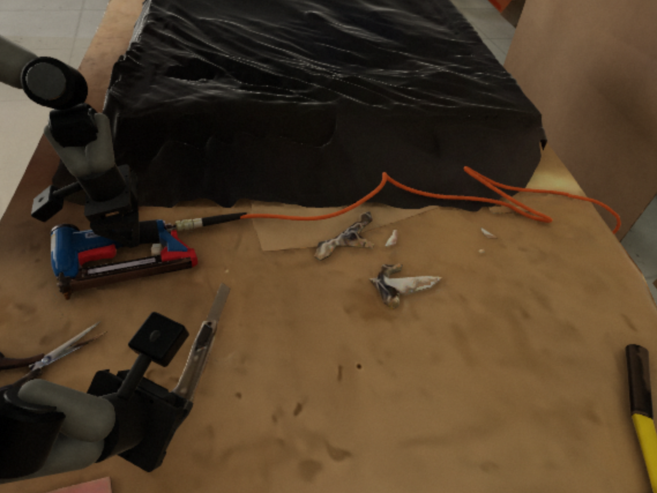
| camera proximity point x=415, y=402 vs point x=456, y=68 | point x=415, y=402 |
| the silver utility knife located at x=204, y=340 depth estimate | 25.3 inches |
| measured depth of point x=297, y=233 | 34.2 inches |
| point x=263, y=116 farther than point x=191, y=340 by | 10.1 inches |
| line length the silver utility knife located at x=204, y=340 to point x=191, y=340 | 3.1 inches |
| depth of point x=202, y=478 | 23.1 inches |
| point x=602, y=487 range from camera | 23.6 inches |
